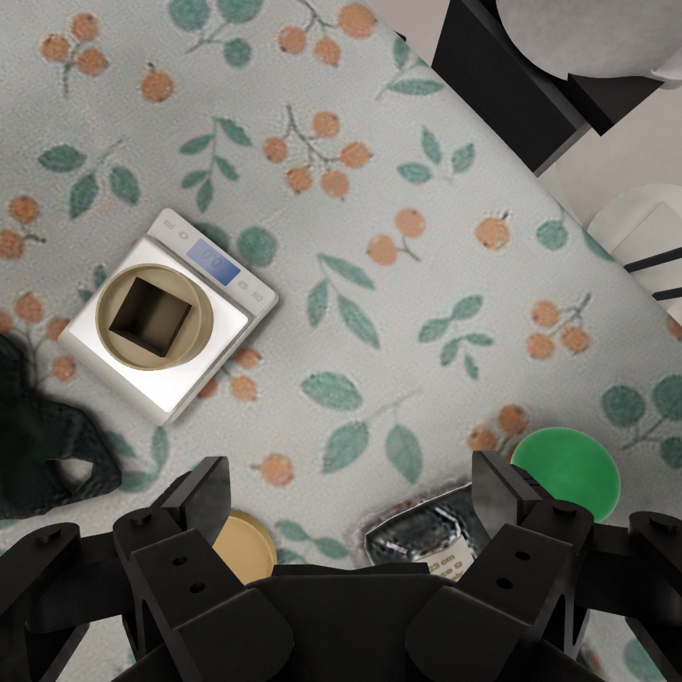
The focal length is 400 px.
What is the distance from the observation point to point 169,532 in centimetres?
9.0

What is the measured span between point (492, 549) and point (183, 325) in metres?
0.230

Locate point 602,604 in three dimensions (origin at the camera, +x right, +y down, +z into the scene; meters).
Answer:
(0.058, 0.058, 0.088)

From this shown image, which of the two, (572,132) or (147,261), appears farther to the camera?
(572,132)

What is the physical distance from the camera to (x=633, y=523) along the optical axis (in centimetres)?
8.8

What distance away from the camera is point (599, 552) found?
0.087 m

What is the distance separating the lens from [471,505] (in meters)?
0.269

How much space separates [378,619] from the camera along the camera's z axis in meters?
0.065

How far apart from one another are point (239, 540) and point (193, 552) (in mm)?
243

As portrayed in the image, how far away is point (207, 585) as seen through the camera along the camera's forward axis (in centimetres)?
6.6

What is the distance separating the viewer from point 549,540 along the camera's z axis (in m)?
0.075

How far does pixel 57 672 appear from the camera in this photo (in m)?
0.081

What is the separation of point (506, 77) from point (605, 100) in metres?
0.076

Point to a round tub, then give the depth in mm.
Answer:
(155, 311), 274 mm

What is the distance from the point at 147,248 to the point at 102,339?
2.85 inches

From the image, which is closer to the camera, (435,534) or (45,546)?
(45,546)

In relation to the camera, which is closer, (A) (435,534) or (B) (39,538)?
(B) (39,538)

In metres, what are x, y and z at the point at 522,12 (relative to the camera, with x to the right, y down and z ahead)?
(0.123, -0.223, 0.274)
